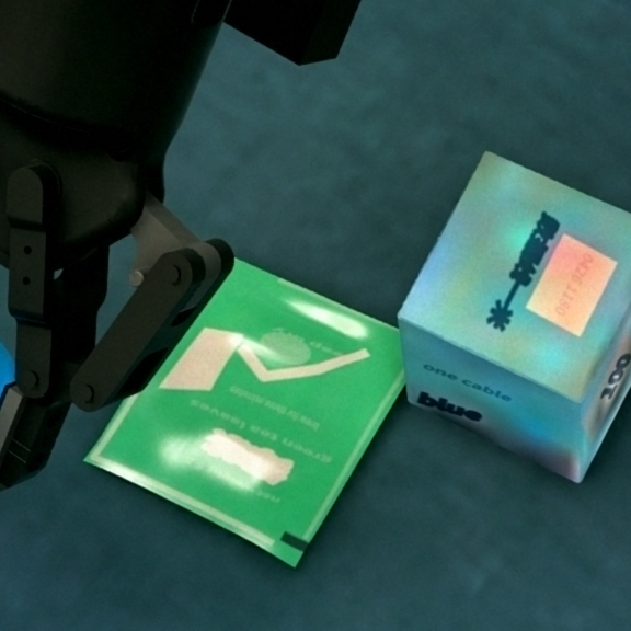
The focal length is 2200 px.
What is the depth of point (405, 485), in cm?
81.3
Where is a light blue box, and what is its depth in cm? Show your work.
Position in the image: (537, 356)
Edges: (474, 433), (589, 195)
Size in the image = √((589 − 474)² + (433 − 195)²) = 264 px
Real size ≈ 9.9 cm
Distance from the camera = focal length × real size ÷ size in the image = 2200 × 9.9 ÷ 264 = 82.5 cm
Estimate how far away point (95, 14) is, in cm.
58.5
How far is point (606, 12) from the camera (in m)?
0.896
